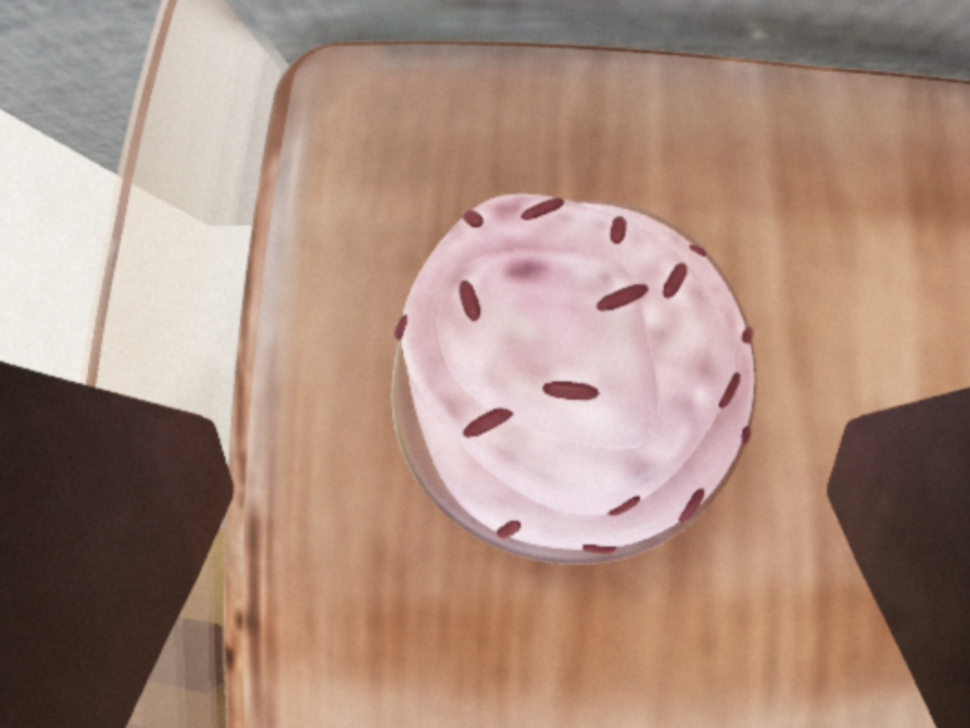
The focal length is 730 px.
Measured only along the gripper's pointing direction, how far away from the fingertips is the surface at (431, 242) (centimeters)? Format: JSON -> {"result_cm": 5.5}
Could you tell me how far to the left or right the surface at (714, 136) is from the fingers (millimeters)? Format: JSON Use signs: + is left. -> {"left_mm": -35}
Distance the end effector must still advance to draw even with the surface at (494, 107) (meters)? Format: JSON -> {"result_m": 0.072}
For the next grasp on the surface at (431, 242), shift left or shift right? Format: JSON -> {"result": "left"}
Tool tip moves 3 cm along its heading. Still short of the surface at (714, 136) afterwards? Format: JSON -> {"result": true}
